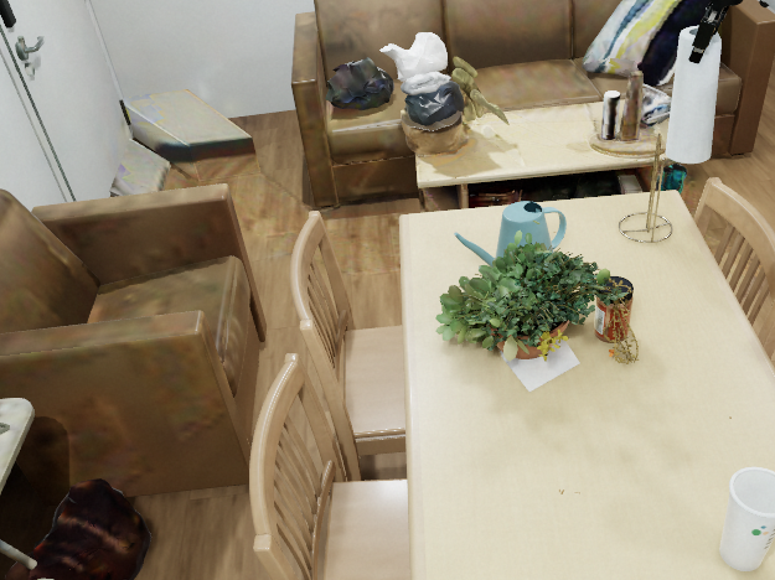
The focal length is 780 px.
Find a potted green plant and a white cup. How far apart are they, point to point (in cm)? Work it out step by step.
Potted green plant: at (517, 301), depth ≈ 155.6 cm
White cup: at (760, 493), depth ≈ 122.8 cm
Difference in the image plane ≈ 45.1 cm
Depth difference = 155.6 - 122.8 = 32.8 cm
Distance = sqrt(difference in the image plane^2 + depth difference^2) = sqrt(45.1^2 + 32.8^2) = 55.8 cm
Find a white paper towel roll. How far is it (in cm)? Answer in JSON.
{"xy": [693, 135], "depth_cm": 162.7}
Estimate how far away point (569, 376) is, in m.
1.629
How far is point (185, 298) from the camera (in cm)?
243.8
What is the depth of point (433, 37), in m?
3.092
